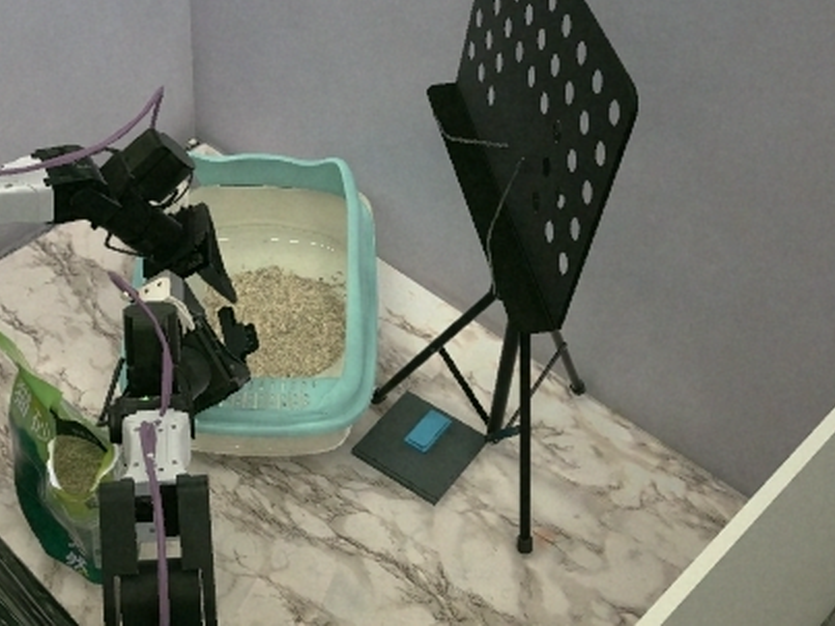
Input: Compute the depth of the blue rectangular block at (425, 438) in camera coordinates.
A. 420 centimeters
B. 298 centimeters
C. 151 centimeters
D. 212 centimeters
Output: C. 151 centimeters
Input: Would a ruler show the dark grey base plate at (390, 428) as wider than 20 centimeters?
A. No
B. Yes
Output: A. No
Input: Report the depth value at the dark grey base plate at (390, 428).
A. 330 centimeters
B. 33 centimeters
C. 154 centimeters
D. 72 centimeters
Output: C. 154 centimeters
